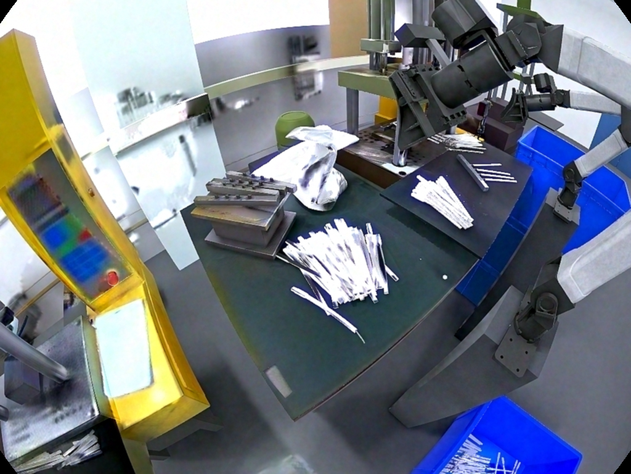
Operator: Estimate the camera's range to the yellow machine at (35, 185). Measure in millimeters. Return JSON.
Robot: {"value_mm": 323}
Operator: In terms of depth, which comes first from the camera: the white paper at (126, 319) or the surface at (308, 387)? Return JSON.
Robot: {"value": "surface at (308, 387)"}
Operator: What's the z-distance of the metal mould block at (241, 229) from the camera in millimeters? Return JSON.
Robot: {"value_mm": 584}
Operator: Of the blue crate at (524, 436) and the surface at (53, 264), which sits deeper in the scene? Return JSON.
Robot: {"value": "blue crate at (524, 436)"}
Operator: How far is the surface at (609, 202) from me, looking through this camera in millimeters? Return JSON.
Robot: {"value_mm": 511}
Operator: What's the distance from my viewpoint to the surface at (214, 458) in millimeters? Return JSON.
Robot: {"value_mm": 879}
